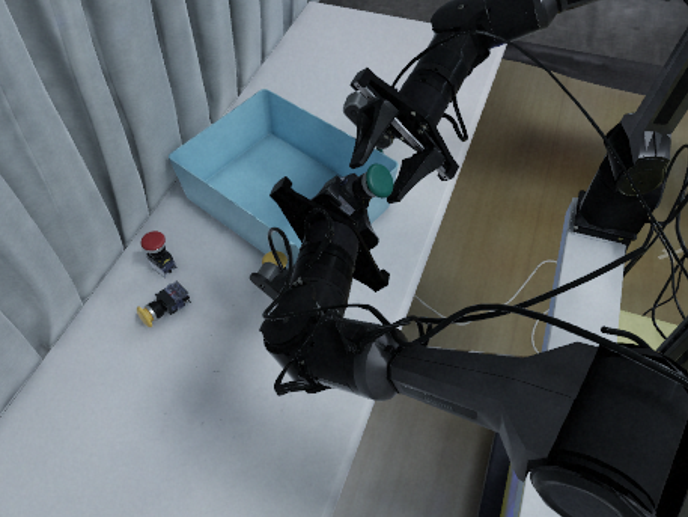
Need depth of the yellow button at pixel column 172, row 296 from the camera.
0.874 m.
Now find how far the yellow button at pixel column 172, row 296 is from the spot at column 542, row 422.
Roughly 0.667 m.
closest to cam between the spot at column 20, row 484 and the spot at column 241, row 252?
The spot at column 20, row 484 is in front.
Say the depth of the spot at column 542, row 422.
I'd estimate 0.323 m.
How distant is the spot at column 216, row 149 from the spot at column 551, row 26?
0.846 m or so.
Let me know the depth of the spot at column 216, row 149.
It's 1.037 m away.
